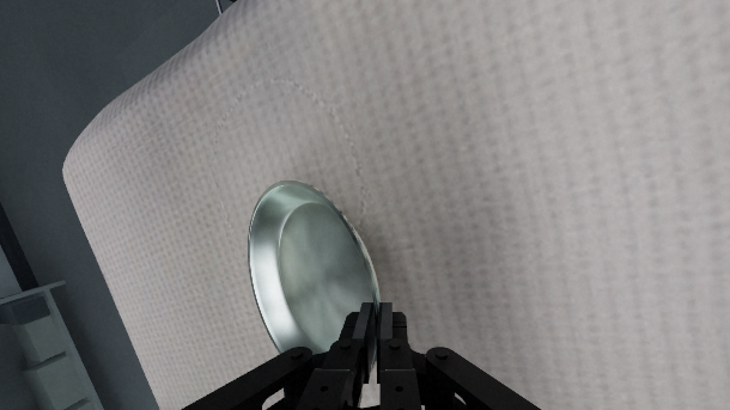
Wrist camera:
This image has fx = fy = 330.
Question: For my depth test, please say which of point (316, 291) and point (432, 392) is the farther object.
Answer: Point (316, 291) is more distant.

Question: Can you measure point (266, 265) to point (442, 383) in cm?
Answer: Estimated: 18.3 centimeters.

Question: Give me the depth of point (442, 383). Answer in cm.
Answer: Depth: 11.8 centimeters.

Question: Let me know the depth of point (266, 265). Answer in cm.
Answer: The depth is 26.7 centimeters.

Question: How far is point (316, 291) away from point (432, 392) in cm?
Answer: That's roughly 12.7 centimeters.

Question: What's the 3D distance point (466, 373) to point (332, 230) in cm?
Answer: I get 12.3 centimeters.

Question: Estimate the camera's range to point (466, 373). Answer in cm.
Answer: Around 11.1 centimeters.

